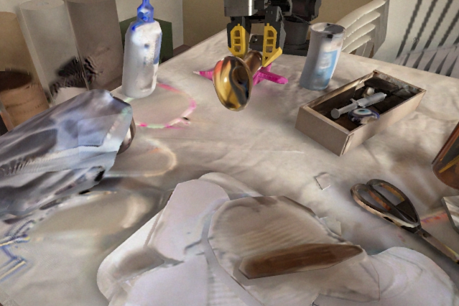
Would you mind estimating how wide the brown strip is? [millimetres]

28

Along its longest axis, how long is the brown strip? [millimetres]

127

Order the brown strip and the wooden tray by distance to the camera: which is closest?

brown strip

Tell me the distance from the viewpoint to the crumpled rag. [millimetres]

381

